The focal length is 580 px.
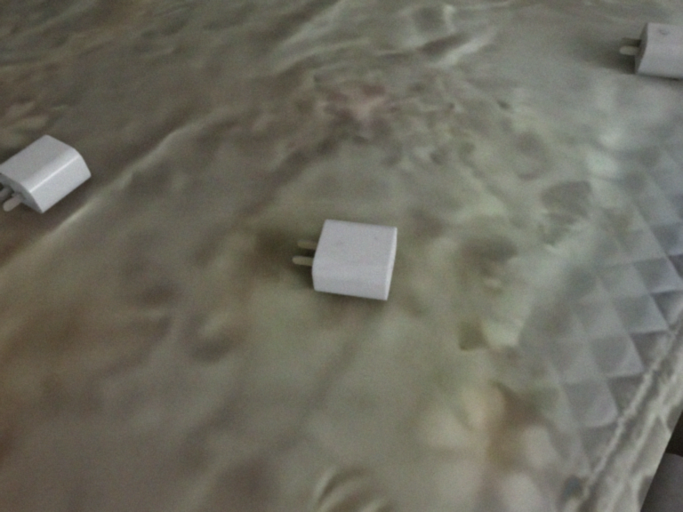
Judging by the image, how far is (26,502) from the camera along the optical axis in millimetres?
274

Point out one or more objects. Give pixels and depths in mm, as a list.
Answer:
- white charger [29,178]: 379 mm

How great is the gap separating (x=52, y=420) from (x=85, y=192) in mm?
173

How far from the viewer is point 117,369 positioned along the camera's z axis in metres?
0.32

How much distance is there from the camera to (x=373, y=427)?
0.29 metres

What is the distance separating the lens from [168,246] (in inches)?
14.68

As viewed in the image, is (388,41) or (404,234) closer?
(404,234)

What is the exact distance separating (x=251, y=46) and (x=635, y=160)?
333 millimetres

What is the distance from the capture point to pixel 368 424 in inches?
11.45

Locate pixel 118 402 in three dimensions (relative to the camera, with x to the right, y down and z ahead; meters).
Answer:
(-0.118, 0.077, 0.305)

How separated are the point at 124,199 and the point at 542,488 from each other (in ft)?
1.04

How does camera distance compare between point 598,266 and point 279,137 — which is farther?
point 279,137

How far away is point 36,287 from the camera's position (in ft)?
1.17

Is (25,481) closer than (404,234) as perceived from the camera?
Yes

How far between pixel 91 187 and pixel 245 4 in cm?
26.9

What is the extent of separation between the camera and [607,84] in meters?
0.46

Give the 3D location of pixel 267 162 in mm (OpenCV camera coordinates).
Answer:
(-54, -68, 420)

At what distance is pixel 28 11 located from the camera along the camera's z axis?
58.2 centimetres
